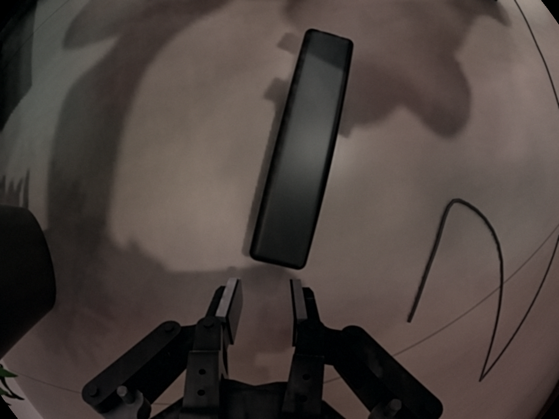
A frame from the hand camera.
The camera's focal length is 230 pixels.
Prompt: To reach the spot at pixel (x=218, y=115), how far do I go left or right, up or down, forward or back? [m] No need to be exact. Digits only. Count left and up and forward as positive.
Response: [+0.06, +0.12, +0.14]

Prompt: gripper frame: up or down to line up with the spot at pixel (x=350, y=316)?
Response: down

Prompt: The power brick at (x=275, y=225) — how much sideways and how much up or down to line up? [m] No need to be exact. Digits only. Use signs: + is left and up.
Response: [-0.01, +0.04]

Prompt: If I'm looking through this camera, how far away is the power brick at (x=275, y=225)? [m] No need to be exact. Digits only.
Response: 0.14

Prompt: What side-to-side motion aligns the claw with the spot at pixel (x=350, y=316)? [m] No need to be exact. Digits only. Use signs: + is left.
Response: -0.09

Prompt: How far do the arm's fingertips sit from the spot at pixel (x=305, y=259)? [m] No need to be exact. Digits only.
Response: 0.04

